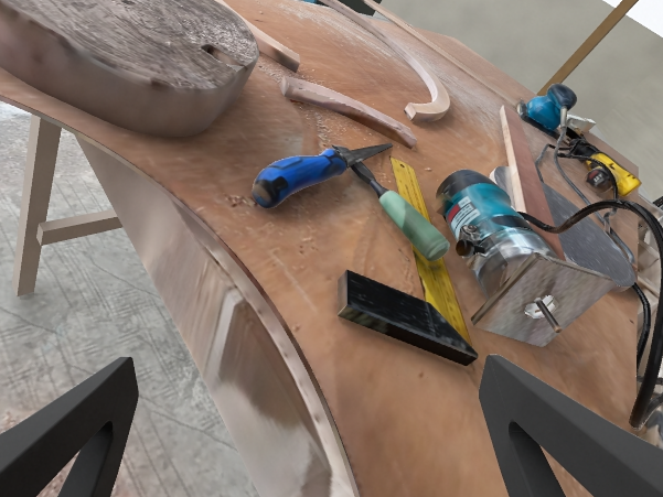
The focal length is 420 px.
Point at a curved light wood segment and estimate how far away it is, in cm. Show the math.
Position in the image: (366, 114)
Opposite edges: (281, 81), (415, 138)
Size in pixels = sqrt((415 - 281)^2 + (138 - 81)^2) = 146 px
True size ≈ 21.7 cm
Depth = focal length * true size / size in pixels = 420 * 21.7 / 146 = 62.4 cm
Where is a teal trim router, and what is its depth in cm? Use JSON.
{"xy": [524, 288], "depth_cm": 35.3}
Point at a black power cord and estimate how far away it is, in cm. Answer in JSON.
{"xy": [659, 333], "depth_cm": 32.9}
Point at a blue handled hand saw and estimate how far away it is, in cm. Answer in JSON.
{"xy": [287, 170], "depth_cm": 37.8}
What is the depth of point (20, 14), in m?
0.308
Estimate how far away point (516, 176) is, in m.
0.680
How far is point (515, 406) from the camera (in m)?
0.090
